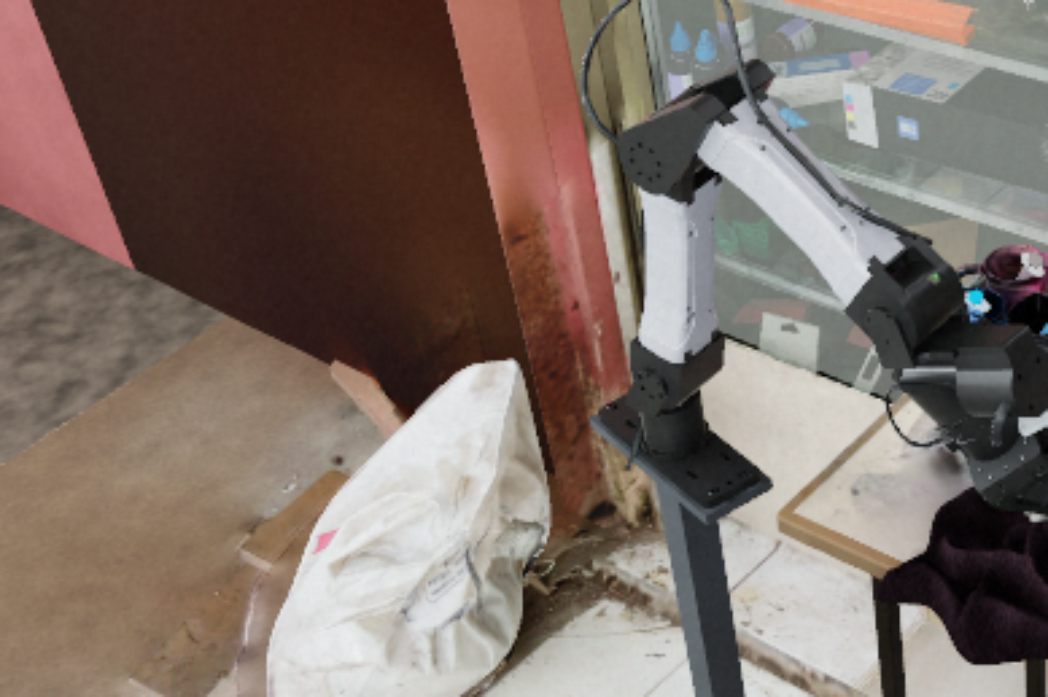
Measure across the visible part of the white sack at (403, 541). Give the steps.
Physical size: about 30.2 cm
Edge pixels: (334, 495), (519, 619)
Size in pixels = sqrt((519 - 334)^2 + (619 - 495)^2) = 223 px
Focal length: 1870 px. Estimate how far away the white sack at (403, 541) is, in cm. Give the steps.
Depth = focal length * physical size / size in pixels = 1870 * 30.2 / 223 = 253.2 cm
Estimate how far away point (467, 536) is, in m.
2.448
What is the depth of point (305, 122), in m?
2.849
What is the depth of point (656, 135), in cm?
154.9
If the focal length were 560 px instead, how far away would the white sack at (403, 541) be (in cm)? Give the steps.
Depth = focal length * physical size / size in pixels = 560 * 30.2 / 223 = 75.8 cm
